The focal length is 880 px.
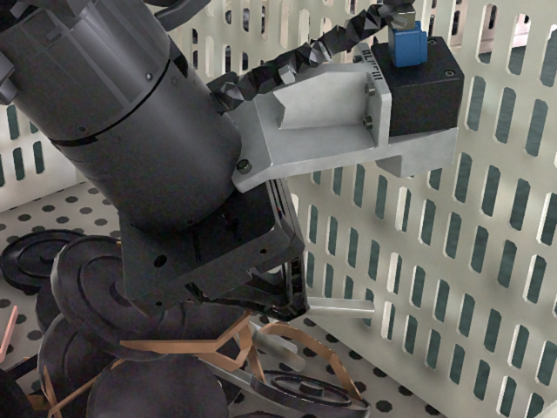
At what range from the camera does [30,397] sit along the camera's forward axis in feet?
1.423

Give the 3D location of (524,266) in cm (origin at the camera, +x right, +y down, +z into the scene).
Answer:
(11.8, 2.7, 42.0)

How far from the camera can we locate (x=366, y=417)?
0.465m

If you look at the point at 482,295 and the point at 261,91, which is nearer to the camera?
the point at 261,91

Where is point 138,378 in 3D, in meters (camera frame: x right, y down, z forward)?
(-0.066, 0.079, 0.411)

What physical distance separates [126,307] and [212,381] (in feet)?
0.207

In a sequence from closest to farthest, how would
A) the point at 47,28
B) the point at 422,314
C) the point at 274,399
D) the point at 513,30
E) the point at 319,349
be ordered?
1. the point at 47,28
2. the point at 513,30
3. the point at 274,399
4. the point at 422,314
5. the point at 319,349

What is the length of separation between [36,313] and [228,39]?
0.196 m

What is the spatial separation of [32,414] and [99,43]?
0.546 ft

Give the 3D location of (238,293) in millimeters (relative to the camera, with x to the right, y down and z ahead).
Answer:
(-18, 37, 387)

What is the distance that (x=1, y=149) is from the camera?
2.068 feet

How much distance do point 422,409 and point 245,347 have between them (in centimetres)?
11.3

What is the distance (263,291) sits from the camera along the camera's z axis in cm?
40.2

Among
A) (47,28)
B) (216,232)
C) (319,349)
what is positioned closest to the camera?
(47,28)

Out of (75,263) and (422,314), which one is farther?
(422,314)

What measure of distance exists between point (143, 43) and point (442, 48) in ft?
0.390

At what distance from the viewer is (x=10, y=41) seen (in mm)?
265

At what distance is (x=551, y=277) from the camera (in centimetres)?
41.0

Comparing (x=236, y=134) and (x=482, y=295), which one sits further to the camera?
(x=482, y=295)

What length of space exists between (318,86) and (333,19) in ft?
0.456

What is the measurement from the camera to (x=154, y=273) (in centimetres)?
32.5

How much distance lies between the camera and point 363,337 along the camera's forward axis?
20.85 inches

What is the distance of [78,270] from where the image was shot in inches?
15.26
